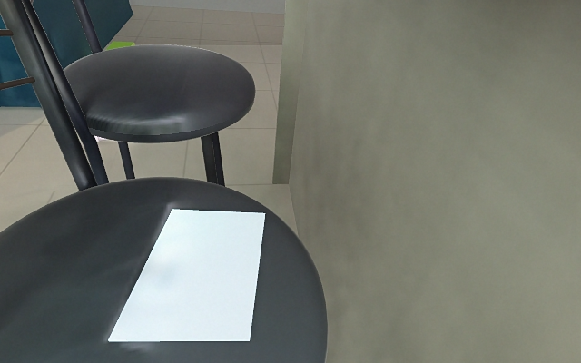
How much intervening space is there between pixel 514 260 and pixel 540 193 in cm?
6.4

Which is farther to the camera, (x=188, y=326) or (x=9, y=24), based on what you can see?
(x=9, y=24)

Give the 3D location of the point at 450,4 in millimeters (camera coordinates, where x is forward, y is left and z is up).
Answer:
(410, -175, 192)

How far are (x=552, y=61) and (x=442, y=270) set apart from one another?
0.796ft

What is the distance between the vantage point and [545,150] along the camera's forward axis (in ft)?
0.94

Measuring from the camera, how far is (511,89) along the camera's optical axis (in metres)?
0.32

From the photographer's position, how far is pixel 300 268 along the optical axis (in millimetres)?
342

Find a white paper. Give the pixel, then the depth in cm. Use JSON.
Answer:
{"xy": [191, 265], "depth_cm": 32.6}

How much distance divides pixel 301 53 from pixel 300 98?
0.15 meters

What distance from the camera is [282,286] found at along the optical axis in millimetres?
323

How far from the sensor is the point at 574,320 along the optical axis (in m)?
0.26

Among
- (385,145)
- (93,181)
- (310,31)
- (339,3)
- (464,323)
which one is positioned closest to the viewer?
(464,323)

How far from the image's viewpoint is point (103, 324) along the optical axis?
27.9 centimetres

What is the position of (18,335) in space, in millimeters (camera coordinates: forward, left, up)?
(268, 193, -109)

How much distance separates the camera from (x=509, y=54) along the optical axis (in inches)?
12.70

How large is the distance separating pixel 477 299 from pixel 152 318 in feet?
0.98

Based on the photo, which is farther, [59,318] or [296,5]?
[296,5]

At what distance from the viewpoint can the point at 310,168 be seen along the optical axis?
46.16 inches
